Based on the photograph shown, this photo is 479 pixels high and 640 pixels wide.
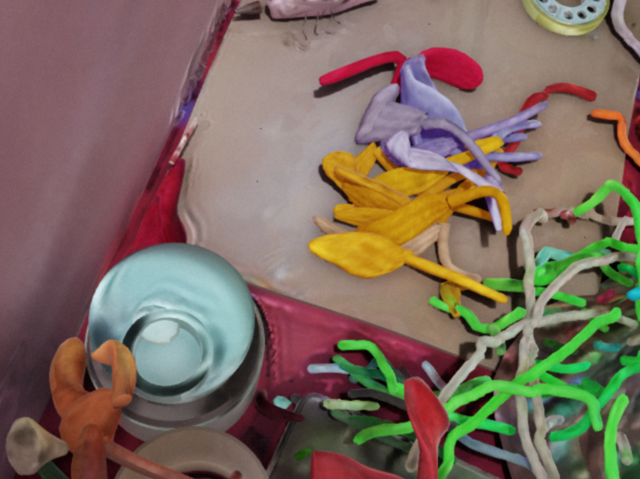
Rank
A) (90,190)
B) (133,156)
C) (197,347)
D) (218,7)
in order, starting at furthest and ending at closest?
(218,7) > (133,156) > (90,190) > (197,347)

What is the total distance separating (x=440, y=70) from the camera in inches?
19.98

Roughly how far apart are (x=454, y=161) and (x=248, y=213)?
0.120m

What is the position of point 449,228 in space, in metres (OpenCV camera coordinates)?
(0.073, -0.006, 0.461)

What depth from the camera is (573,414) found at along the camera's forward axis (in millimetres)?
417

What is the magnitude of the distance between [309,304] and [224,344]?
120 mm

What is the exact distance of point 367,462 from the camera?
1.343ft

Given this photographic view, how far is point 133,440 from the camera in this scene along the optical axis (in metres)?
0.412

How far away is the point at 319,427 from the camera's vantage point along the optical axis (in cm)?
41.3

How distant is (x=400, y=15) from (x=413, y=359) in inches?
8.98

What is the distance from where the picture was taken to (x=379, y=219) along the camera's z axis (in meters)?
0.452

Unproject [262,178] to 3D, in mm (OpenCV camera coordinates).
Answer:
(-33, -35, 475)

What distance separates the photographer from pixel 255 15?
0.520 metres

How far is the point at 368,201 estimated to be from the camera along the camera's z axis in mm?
456

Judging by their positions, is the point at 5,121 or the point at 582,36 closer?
the point at 5,121

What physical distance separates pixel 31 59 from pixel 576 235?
334 mm

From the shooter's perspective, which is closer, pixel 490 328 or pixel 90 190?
pixel 90 190
